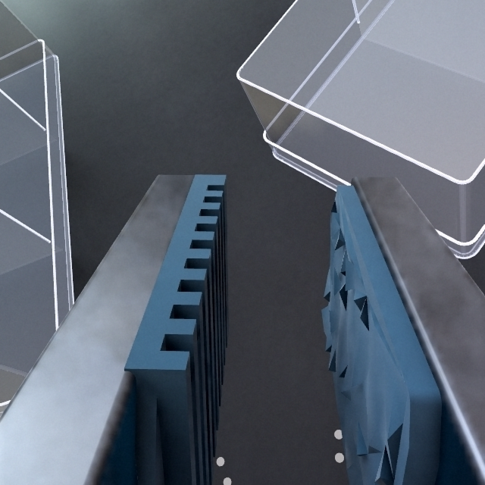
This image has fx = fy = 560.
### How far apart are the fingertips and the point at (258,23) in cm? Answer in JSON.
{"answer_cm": 24.6}

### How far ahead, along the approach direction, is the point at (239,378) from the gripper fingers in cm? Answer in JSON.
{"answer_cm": 10.8}

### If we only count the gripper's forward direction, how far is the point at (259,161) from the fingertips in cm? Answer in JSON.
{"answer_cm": 18.1}

